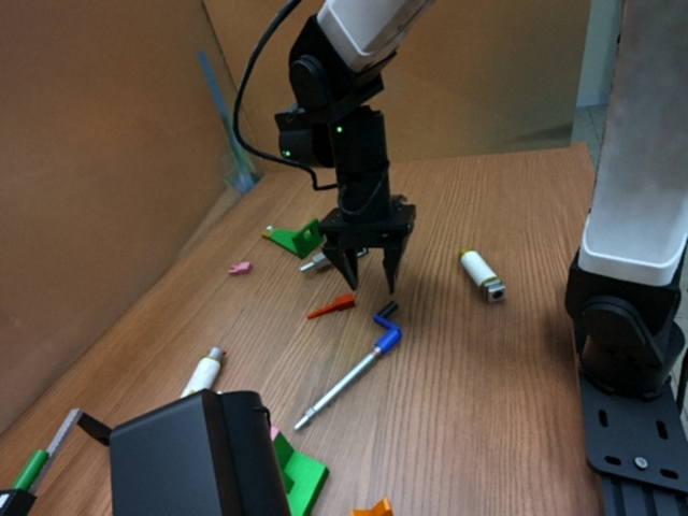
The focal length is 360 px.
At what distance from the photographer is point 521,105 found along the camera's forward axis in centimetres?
73.8

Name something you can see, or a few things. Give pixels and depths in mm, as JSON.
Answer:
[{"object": "white cylinder", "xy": [474, 270], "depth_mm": 514}, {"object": "stand", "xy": [284, 239], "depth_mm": 733}, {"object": "crank", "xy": [382, 315], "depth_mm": 508}, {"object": "wedge", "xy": [339, 304], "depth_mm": 543}]

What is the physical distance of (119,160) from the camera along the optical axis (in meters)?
0.669

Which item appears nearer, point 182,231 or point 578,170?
point 578,170

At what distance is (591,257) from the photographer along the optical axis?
0.835 feet

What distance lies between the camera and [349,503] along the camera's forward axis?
34.9cm

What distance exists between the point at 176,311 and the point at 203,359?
0.193 m

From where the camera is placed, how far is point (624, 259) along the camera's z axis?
0.791 feet

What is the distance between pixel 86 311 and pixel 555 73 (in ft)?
3.188

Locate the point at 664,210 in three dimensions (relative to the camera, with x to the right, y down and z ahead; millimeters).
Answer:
(194, -29, 215)

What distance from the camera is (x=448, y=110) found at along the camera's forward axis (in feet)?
2.590

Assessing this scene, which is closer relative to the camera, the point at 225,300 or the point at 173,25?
the point at 225,300

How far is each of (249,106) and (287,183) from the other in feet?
0.717

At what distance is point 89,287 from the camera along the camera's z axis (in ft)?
2.075

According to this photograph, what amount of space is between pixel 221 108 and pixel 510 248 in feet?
2.440

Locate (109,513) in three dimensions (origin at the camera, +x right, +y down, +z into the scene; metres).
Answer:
(-0.263, 0.286, 0.400)

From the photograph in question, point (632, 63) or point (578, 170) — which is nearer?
point (632, 63)

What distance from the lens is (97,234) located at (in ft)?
2.098
